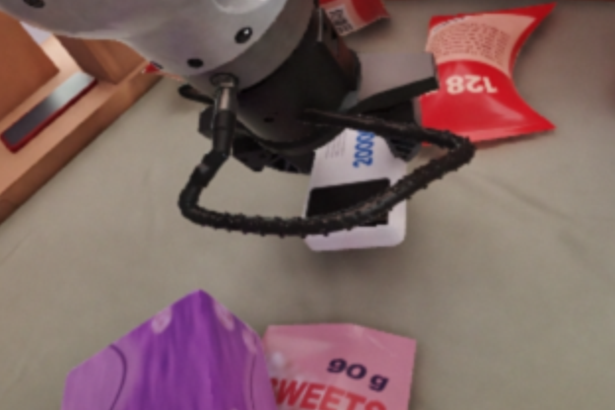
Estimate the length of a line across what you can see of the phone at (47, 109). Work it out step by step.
True size ≈ 16.0 cm
Edge pixels: (5, 145), (90, 75)
Size in pixels = √((90 - 5)² + (145 - 75)²) = 110 px
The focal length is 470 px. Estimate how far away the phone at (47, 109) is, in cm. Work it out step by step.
Distance from the camera = focal length · true size / size in pixels = 470 · 16.0 / 110 = 68.4 cm
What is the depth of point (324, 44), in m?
0.219
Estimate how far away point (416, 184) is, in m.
0.165
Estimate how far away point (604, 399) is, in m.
0.240
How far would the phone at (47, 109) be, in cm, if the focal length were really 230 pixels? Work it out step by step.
Distance from the camera = focal length · true size / size in pixels = 230 · 16.0 / 110 = 33.5 cm
